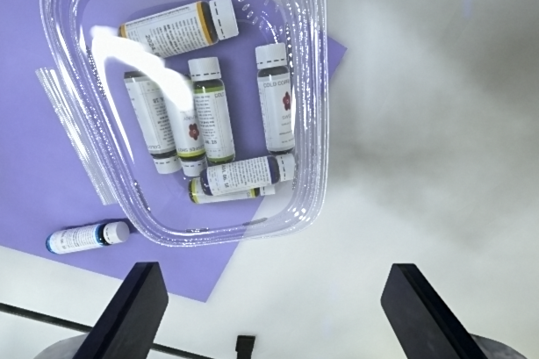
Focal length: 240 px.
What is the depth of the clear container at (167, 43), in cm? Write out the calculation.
True size ≈ 16.5 cm
Edges: (38, 78), (328, 75)
Size in the image = √((328 − 38)² + (78 − 75)²) = 290 px
Depth = focal length × true size ÷ size in the image = 240 × 16.5 ÷ 290 = 13.7 cm
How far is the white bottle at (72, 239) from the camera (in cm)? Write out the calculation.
True size ≈ 6.2 cm
Edges: (45, 245), (103, 234)
Size in the image = √((103 − 45)² + (245 − 234)²) = 59 px
Depth = focal length × true size ÷ size in the image = 240 × 6.2 ÷ 59 = 25.2 cm
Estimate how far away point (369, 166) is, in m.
0.238
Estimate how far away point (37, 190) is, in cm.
24.0
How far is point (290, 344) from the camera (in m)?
0.387
